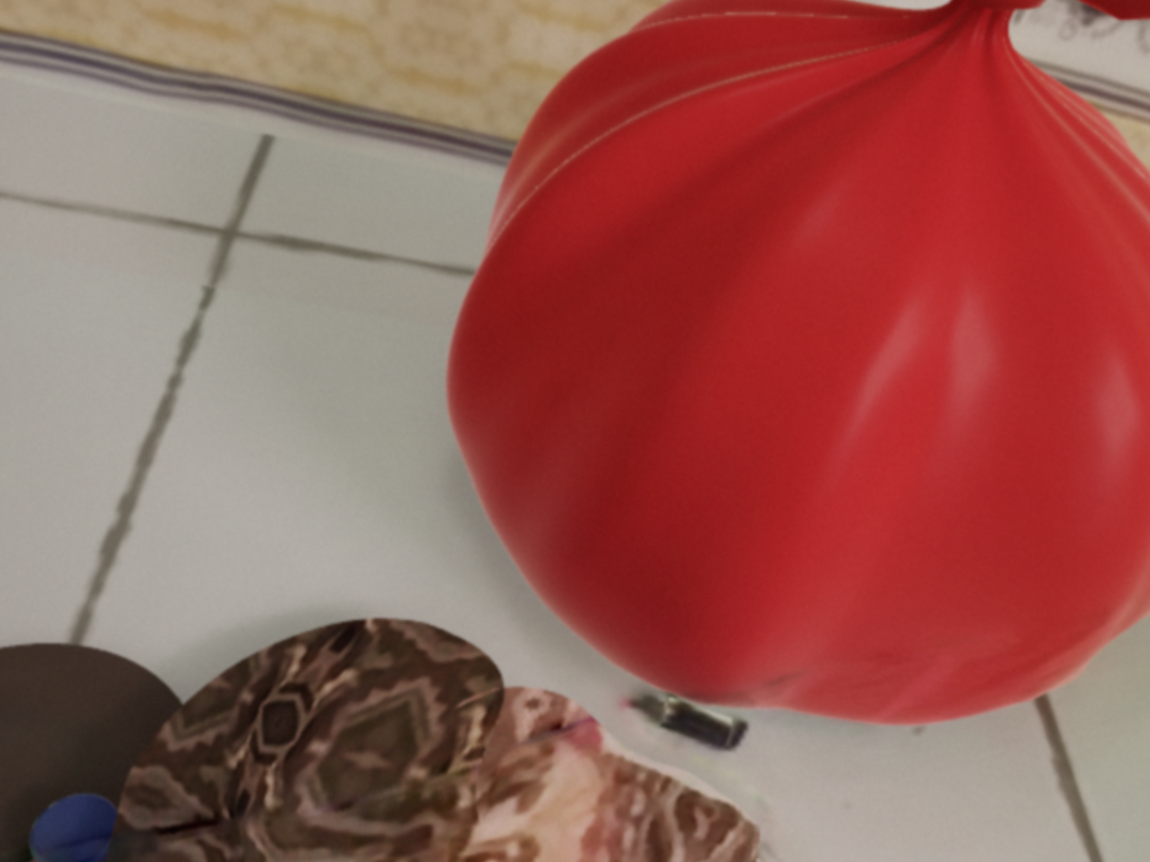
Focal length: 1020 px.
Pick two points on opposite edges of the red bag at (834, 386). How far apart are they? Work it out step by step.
Actual size: about 20.0 cm
Opposite edges: (810, 714), (864, 1)
Apparent size = sqrt((864 - 810)^2 + (714 - 1)^2) = 715 px
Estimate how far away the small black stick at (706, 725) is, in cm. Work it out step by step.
Actual size: about 2.1 cm
Opposite edges: (663, 711), (730, 734)
Apparent size = sqrt((730 - 663)^2 + (734 - 711)^2) = 71 px
Depth = focal length * actual size / apparent size = 1020 * 2.1 / 71 = 30.2 cm
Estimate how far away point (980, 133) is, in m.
0.26
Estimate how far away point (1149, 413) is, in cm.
25.7
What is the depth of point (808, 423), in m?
0.23
